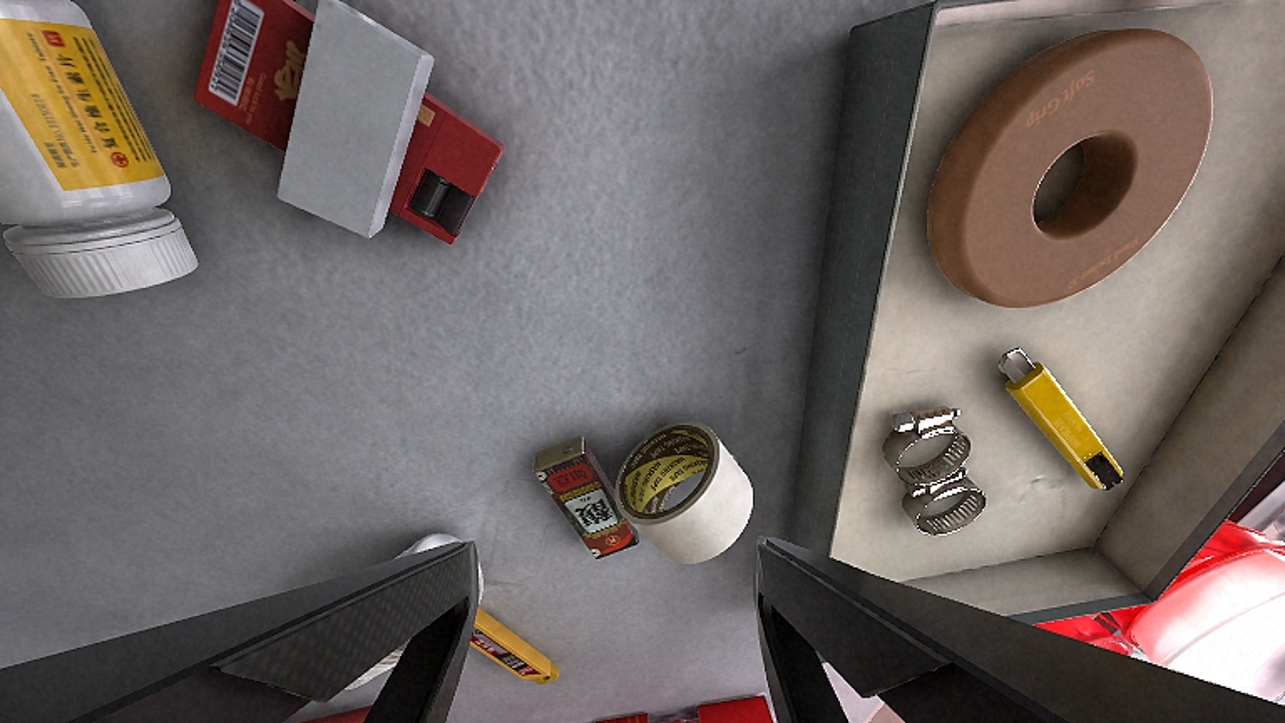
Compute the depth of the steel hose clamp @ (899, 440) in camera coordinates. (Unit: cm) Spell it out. twenty-one centimetres
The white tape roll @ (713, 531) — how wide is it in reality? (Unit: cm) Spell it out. six centimetres
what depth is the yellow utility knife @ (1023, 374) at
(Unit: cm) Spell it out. twenty centimetres
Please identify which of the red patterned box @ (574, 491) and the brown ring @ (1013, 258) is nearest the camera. the brown ring
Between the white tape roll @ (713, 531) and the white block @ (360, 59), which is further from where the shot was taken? the white tape roll
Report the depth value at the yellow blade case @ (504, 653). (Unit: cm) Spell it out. twenty-six centimetres
